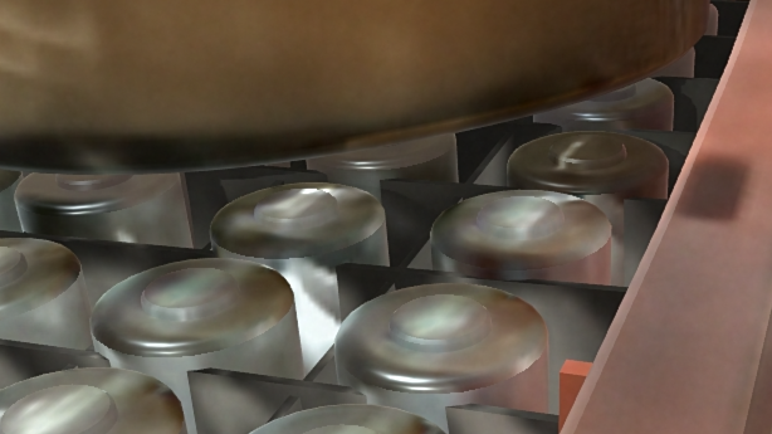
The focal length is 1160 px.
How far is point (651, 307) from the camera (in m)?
0.103
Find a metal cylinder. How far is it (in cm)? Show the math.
Pixel: (553, 238)
Edge pixels: (431, 230), (610, 239)
Apparent size = sqrt((610 - 431)^2 + (239 - 230)^2) = 179 px
True size: about 3.3 cm
Depth = focal length * true size / apparent size = 1160 * 3.3 / 179 = 21.4 cm
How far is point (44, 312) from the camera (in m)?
0.197
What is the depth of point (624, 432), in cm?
8.6
